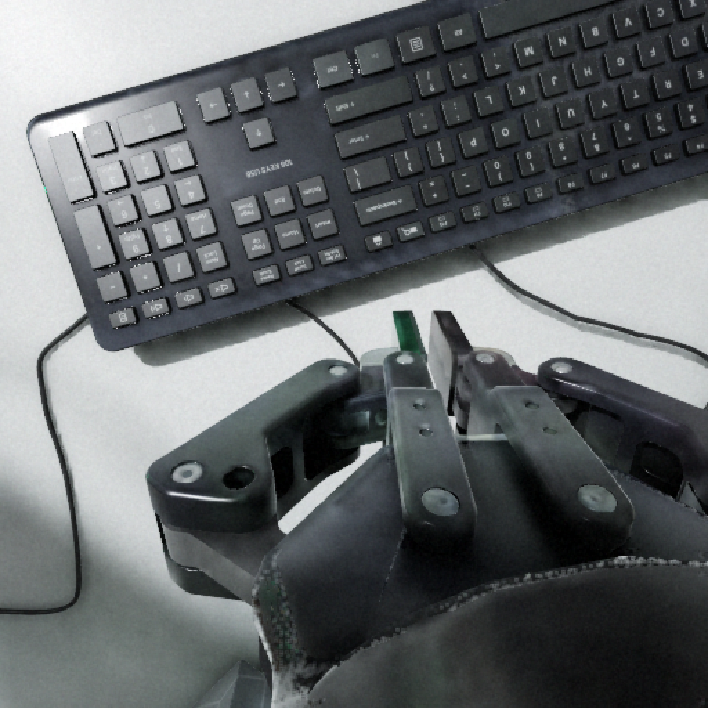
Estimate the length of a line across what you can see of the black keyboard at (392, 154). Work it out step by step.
Physical span ≈ 13.5 cm
Endpoints: (353, 22), (424, 258)
Apparent span = sqrt((424 - 353)^2 + (258 - 22)^2) = 246 px
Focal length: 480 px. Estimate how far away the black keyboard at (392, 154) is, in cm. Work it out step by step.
Distance from the camera = focal length * physical span / apparent span = 480 * 13.5 / 246 = 26.3 cm
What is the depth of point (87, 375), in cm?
29.9
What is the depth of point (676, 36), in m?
0.267
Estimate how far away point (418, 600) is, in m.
0.066
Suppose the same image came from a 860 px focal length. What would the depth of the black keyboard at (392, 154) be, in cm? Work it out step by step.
Distance from the camera = focal length * physical span / apparent span = 860 * 13.5 / 246 = 47.2 cm
